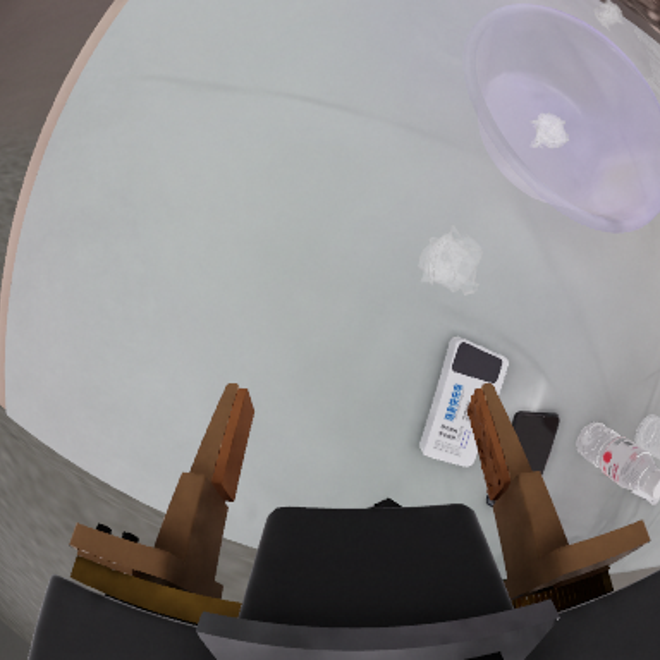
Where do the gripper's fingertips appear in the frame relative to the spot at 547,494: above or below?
In the frame, the gripper's fingertips are above the spot at 547,494.

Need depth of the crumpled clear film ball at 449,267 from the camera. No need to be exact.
14 inches or so.

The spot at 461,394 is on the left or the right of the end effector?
Going by the photo, right.

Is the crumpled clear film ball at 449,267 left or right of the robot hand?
Right.

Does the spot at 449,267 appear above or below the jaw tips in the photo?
The spot at 449,267 appears above the jaw tips in the photo.

